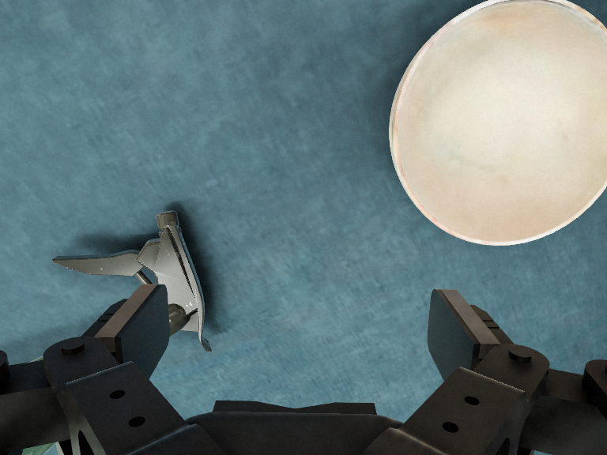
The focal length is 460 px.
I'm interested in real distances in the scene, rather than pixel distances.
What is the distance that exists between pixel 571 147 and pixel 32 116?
0.30m

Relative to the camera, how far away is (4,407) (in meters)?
0.10

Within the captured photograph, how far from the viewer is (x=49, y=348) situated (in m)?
0.10

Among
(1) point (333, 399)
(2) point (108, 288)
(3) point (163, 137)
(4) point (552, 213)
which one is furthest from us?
(1) point (333, 399)

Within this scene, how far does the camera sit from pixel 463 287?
0.30m

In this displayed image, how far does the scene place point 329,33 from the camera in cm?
25.4

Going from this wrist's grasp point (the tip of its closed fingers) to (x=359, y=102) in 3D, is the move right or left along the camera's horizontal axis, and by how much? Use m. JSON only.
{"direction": "right", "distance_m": 0.034}

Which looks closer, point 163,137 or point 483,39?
point 483,39

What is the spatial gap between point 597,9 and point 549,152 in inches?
3.39

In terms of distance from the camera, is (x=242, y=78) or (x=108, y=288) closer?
(x=242, y=78)

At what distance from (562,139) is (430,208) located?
8.7 cm

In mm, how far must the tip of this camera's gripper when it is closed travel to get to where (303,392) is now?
179

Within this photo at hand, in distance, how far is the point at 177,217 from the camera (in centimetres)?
26.7

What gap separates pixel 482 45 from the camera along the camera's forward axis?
24.6cm

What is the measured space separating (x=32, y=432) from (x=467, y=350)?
0.10 metres

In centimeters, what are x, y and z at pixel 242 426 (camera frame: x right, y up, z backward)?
(-1.1, -3.5, -8.1)

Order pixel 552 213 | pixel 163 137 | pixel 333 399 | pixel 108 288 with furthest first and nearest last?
pixel 333 399 > pixel 108 288 > pixel 163 137 > pixel 552 213

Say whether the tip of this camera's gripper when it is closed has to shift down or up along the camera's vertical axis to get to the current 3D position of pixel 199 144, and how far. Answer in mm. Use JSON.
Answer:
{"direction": "up", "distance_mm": 75}

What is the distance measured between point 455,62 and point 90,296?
0.846ft

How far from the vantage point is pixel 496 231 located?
0.24 meters

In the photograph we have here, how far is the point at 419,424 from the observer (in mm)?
73

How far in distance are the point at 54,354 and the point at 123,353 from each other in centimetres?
1.6

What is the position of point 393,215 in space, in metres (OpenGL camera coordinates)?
(0.056, 0.008, -0.283)

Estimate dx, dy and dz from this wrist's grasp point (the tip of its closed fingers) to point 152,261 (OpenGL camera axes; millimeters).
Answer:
(-85, 7, -108)

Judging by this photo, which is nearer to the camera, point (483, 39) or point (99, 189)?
point (483, 39)

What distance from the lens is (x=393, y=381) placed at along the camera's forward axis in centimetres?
31.4

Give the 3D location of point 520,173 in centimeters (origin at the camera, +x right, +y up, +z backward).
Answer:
(12.7, 3.2, -26.7)
